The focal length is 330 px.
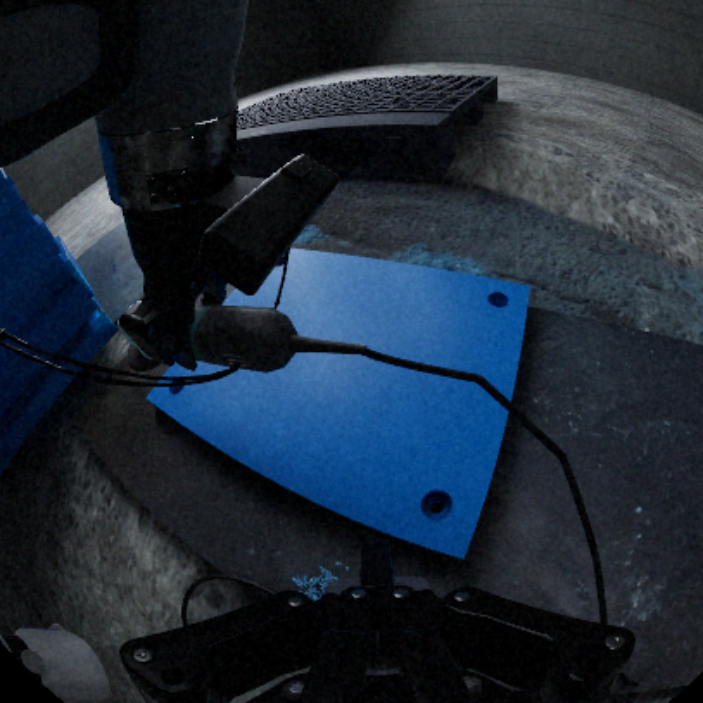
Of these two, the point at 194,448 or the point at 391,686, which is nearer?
the point at 391,686

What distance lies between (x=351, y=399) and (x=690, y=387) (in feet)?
1.526

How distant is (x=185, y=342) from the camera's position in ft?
0.840

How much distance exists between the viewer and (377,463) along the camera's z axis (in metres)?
0.322

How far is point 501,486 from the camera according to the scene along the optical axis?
300 millimetres

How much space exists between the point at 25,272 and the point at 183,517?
47.0 cm

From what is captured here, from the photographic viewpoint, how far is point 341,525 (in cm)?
31.1

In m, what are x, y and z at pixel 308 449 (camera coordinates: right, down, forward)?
(-0.046, 0.105, 0.346)

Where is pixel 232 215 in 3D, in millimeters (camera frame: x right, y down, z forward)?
(-60, -66, 148)

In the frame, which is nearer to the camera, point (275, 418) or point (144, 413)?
point (275, 418)

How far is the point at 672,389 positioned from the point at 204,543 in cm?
61.1

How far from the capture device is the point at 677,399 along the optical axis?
11.17 inches

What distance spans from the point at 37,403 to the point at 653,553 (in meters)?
0.927

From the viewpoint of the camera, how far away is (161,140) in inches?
4.78

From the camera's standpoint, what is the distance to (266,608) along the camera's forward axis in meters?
0.075

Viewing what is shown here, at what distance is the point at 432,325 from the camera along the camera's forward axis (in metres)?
0.417

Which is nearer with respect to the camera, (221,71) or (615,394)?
(221,71)

